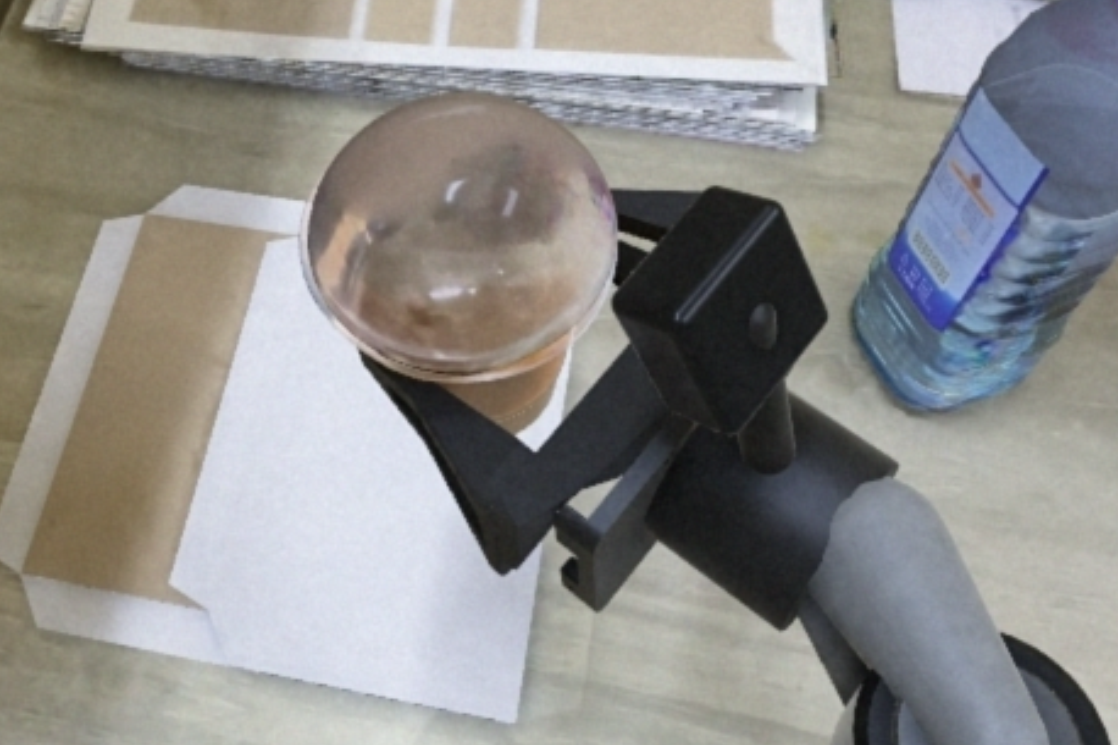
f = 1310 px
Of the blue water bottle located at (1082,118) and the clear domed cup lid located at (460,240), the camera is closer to the clear domed cup lid.
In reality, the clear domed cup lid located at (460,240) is 8.5 centimeters wide.
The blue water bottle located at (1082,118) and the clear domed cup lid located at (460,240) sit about 28.1 centimeters from each other.
